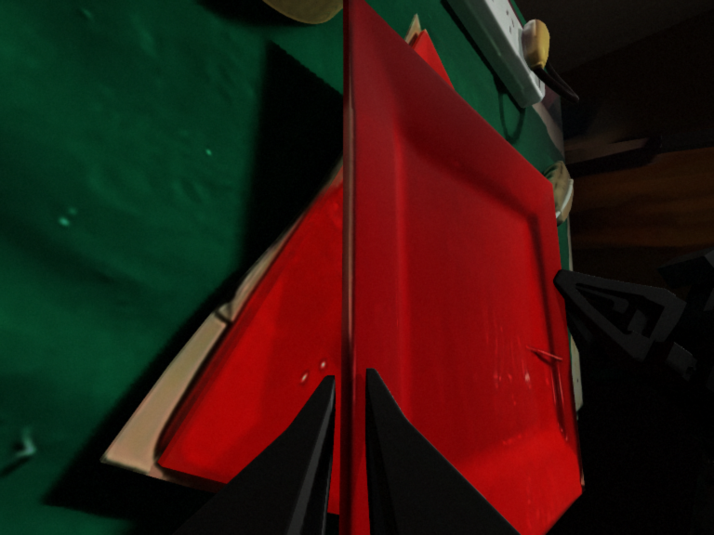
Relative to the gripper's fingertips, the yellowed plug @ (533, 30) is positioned 7 inches to the right, 6 inches up and 12 inches forward.
